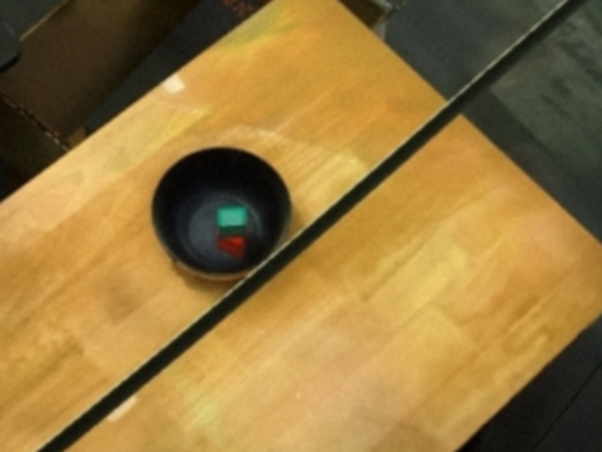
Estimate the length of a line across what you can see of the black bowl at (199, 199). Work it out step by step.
True size ≈ 16.7 cm
Edges: (173, 259), (269, 163)
Apparent size = sqrt((269 - 173)^2 + (259 - 163)^2) = 136 px
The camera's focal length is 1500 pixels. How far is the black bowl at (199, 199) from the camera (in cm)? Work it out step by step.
Distance from the camera = focal length * true size / apparent size = 1500 * 16.7 / 136 = 184.2 cm
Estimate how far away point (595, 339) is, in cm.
259.5
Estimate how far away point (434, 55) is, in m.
2.870
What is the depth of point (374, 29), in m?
2.435
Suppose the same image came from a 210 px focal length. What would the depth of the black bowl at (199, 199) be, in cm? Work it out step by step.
Distance from the camera = focal length * true size / apparent size = 210 * 16.7 / 136 = 25.8 cm
